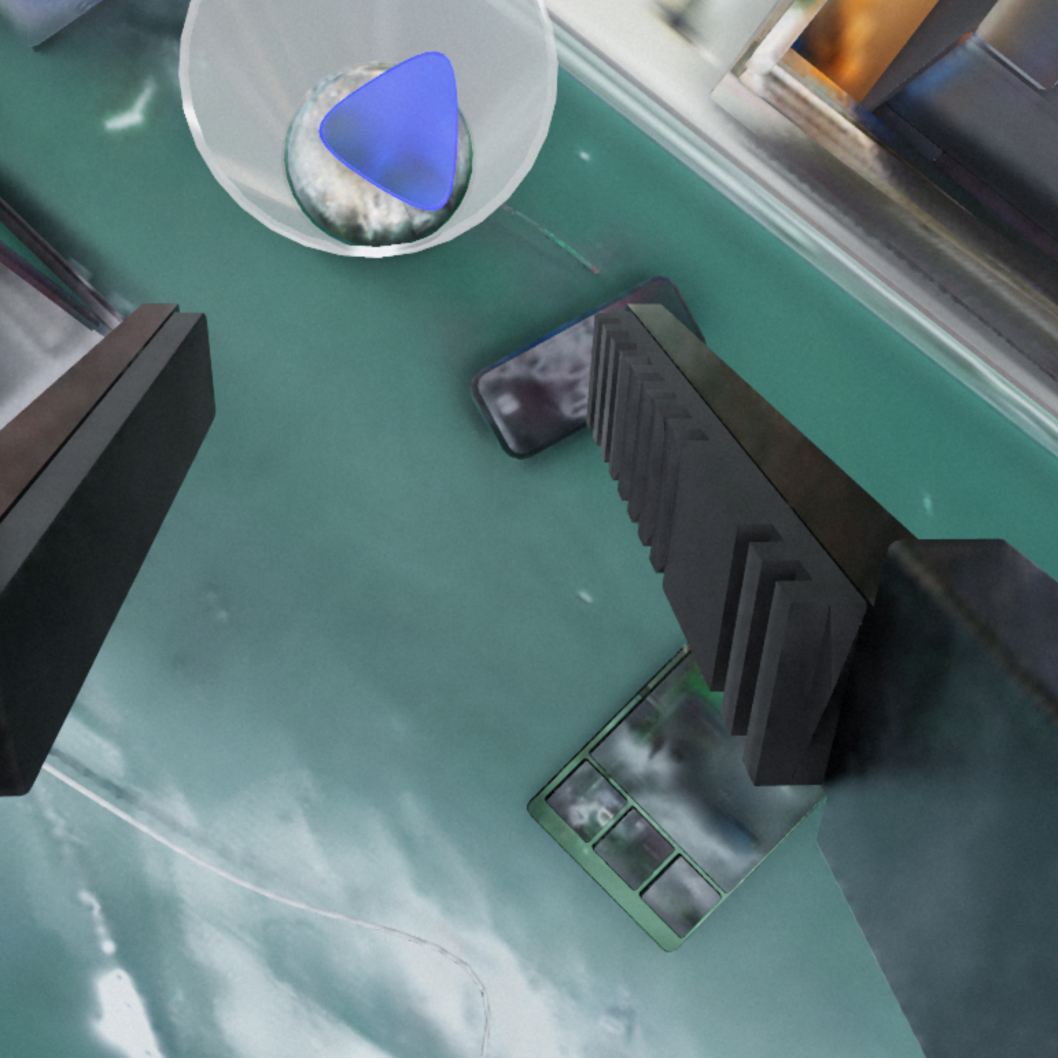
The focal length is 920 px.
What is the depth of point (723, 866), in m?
0.24
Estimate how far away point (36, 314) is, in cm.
23.2
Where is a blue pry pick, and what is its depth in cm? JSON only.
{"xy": [405, 135], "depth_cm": 23.1}
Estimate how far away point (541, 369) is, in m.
0.23
